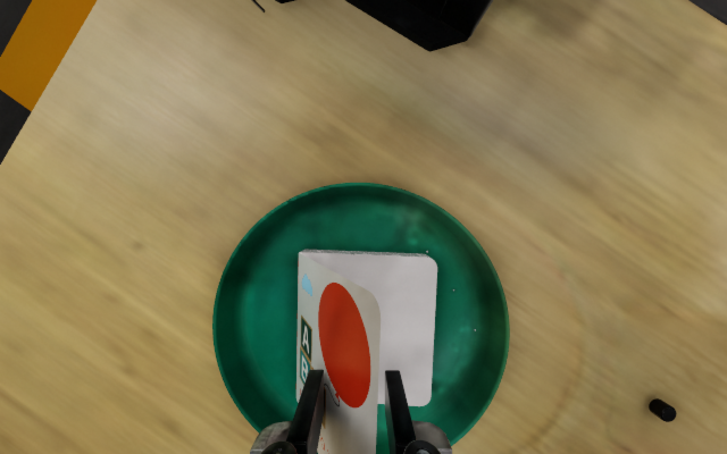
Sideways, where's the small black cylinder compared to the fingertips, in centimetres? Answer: Right by 19.9 cm
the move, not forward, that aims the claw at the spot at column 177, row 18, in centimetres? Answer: Left by 12.8 cm, up by 22.6 cm
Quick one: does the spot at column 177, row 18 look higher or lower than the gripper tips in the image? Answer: Higher
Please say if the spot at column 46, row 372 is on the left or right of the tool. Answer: Left
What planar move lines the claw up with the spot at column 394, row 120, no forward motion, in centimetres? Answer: Right by 2.6 cm, up by 15.1 cm
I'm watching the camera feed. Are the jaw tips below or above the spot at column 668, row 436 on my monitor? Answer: Above
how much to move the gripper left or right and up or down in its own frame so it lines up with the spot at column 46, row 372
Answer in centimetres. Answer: Left by 24.1 cm, down by 3.6 cm
